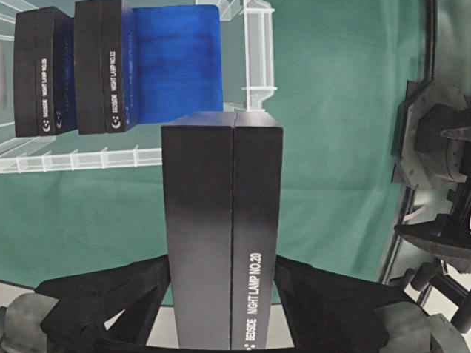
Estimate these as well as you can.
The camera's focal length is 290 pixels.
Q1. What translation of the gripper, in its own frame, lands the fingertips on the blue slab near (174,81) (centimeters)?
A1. Left 6.5 cm, up 8.9 cm and forward 24.6 cm.

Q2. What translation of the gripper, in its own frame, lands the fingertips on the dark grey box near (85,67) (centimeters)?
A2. Left 13.9 cm, up 10.7 cm and forward 14.5 cm.

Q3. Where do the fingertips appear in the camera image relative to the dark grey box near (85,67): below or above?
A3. Below.

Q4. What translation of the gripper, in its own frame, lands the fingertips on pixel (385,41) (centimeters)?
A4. Right 26.2 cm, up 16.6 cm and forward 31.6 cm.

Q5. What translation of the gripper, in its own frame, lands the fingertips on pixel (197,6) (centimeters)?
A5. Left 3.7 cm, up 18.8 cm and forward 25.4 cm.

